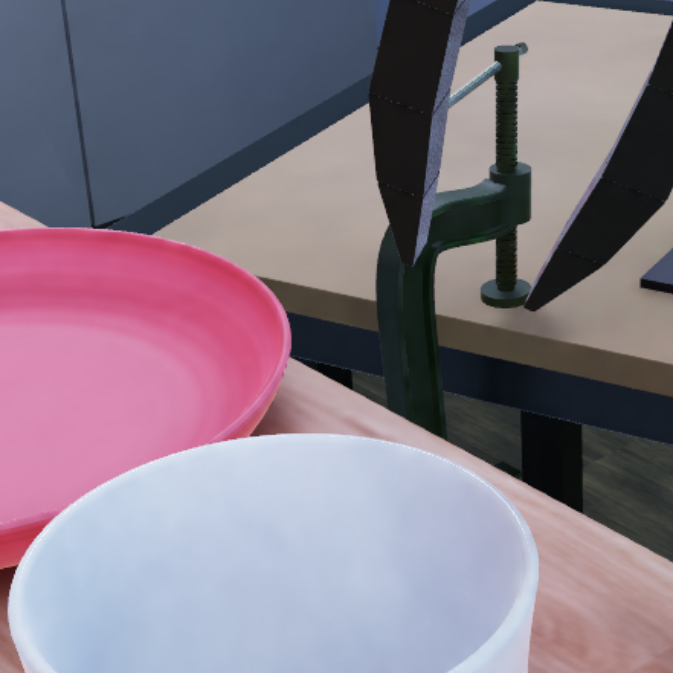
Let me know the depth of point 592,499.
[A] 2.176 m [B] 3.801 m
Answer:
A
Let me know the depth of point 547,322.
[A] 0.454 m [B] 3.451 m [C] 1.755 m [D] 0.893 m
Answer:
D
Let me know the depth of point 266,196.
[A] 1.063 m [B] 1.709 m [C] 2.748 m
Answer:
A
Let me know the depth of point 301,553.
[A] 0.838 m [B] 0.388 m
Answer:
B
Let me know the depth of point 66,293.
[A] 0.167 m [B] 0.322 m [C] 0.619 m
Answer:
C
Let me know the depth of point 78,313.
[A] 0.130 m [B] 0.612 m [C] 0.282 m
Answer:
B
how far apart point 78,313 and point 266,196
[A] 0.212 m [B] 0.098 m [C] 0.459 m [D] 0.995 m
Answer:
C
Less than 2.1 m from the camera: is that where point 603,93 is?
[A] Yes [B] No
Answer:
A
